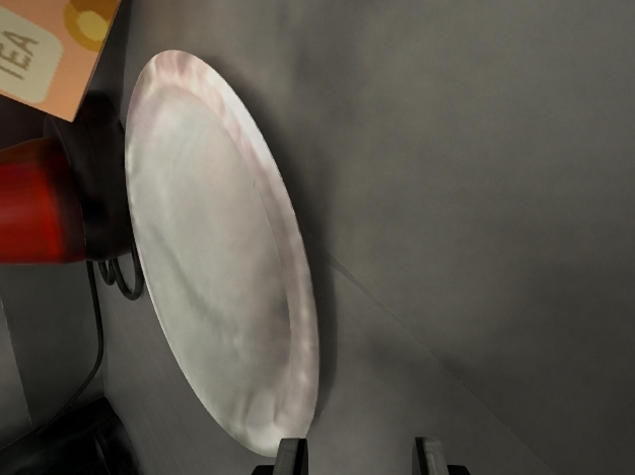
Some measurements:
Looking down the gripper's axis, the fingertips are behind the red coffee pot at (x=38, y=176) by 24.4 cm.
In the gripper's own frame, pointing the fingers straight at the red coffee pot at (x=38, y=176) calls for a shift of 25.4 cm to the left and 1.9 cm up.
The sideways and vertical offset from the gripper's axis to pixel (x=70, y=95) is 20.8 cm to the left and 8.2 cm up.
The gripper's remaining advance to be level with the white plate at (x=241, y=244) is 13.5 cm.
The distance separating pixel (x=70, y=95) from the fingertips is 32.2 cm.
